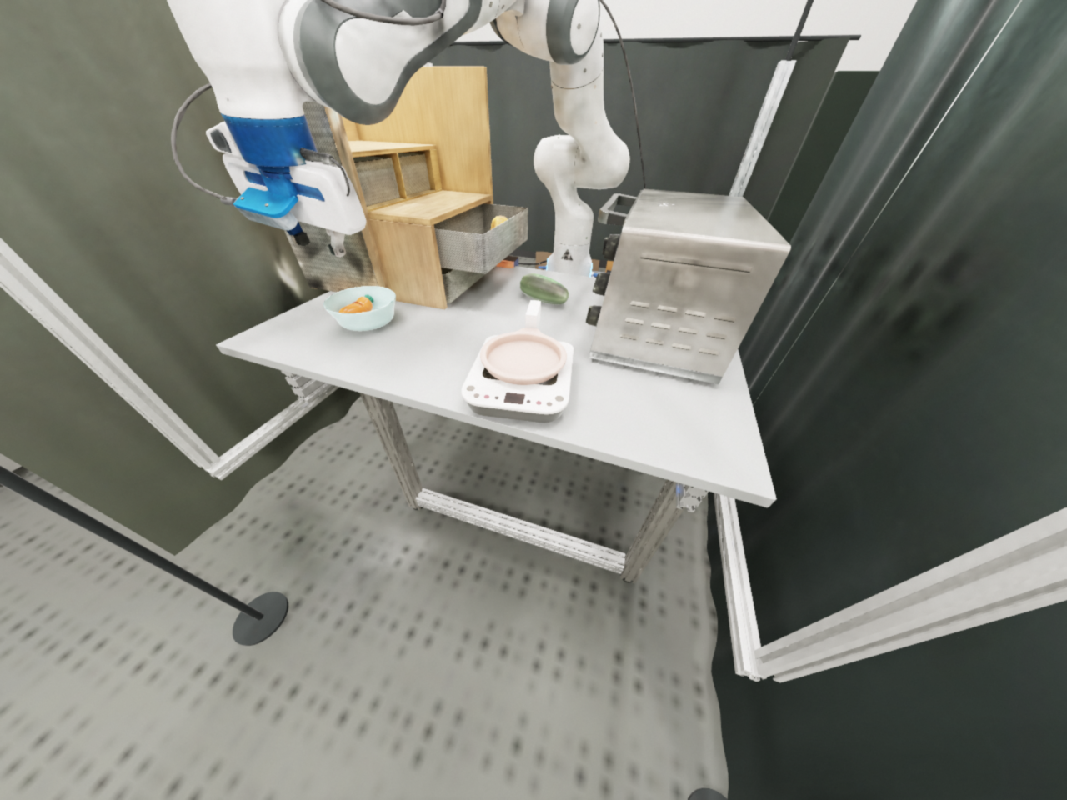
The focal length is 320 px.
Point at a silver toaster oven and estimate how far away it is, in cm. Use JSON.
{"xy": [718, 287], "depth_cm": 42.6}
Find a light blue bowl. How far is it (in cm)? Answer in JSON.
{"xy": [383, 297], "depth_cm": 66.6}
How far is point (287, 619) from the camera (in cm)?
97.8
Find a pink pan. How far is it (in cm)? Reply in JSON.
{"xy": [503, 354], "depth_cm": 50.8}
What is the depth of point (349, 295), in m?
0.65
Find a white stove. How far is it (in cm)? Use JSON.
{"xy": [552, 404], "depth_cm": 42.6}
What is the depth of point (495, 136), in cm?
147.5
